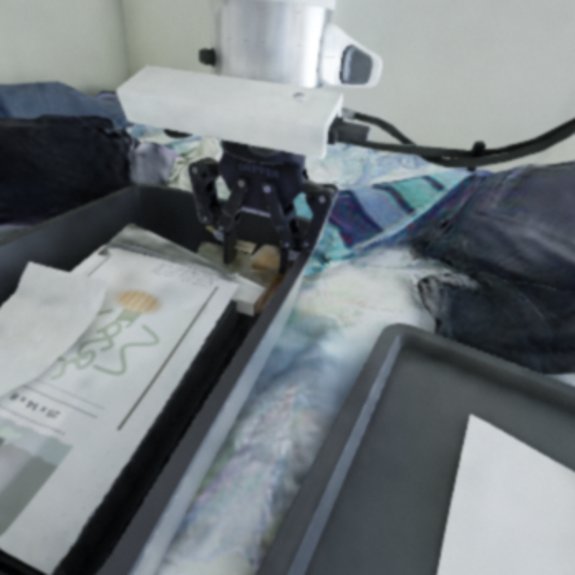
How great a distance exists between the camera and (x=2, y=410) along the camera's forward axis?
205 millimetres

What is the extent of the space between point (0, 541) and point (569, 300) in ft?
1.781

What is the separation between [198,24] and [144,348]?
1.426 meters

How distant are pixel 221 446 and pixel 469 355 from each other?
25.8 centimetres

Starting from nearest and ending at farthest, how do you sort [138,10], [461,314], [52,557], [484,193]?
[52,557]
[461,314]
[484,193]
[138,10]

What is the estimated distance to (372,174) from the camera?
74.3 centimetres

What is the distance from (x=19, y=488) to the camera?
0.577 feet

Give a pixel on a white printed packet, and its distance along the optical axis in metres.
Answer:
[95, 401], 0.216 metres

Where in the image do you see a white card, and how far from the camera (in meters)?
(509,549), 0.227 meters

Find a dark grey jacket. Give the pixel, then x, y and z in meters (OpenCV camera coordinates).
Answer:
[572, 214], at (0.357, -0.091, 0.447)

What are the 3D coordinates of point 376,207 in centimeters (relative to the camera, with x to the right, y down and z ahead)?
(14.0, -12.5, 55.4)

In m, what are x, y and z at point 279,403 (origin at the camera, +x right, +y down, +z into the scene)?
(-0.008, 0.105, 0.316)

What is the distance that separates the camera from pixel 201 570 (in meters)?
0.211

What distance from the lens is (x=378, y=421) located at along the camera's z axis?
11.83 inches

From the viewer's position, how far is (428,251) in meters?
0.567

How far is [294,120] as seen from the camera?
7.30 inches

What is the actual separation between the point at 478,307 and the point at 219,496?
339mm

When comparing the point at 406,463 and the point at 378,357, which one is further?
the point at 378,357

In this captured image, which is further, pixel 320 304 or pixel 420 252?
pixel 420 252

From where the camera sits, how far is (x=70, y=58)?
4.005 ft
